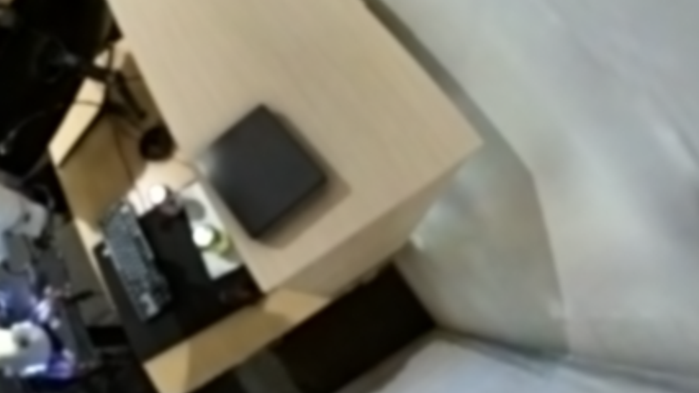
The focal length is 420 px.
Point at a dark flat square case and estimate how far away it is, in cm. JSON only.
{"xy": [262, 156], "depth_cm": 37.4}
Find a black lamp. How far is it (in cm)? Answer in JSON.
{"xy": [166, 140], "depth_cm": 121.5}
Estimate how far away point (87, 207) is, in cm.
119.8
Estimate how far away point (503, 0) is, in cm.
29.6
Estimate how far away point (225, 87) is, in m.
0.41
